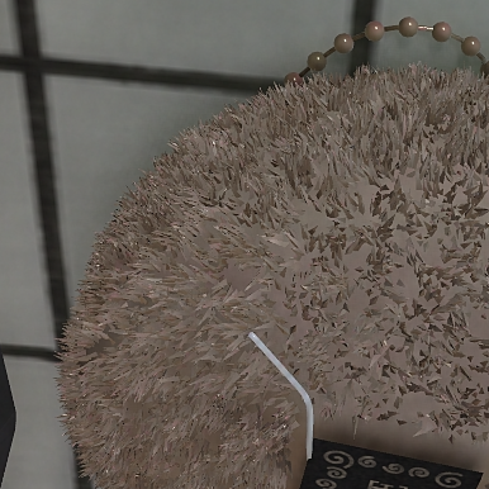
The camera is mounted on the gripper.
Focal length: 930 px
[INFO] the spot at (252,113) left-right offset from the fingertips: 0.5 inches left
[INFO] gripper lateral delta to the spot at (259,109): 0.5 inches left
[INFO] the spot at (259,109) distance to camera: 4.1 inches
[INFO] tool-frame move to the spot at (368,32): 0.0 inches right, 1.6 inches up, 0.6 inches forward
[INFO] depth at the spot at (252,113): 4.0 inches
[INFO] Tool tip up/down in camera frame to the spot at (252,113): up
